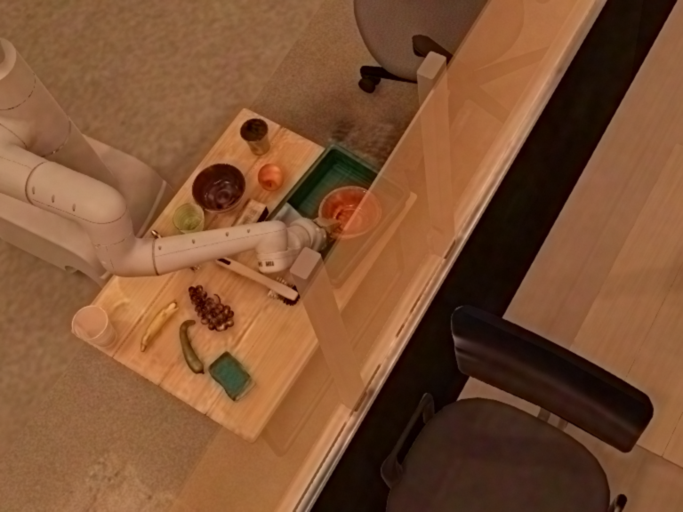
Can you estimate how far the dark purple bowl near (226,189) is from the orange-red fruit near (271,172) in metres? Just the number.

0.15

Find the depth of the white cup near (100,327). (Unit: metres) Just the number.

2.59

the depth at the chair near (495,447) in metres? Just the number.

2.31

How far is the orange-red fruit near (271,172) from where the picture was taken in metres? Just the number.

2.67

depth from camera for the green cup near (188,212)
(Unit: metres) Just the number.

2.69

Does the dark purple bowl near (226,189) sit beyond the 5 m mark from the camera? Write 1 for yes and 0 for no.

0

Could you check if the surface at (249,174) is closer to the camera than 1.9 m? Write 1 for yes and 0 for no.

0

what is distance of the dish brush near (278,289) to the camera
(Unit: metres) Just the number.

2.56

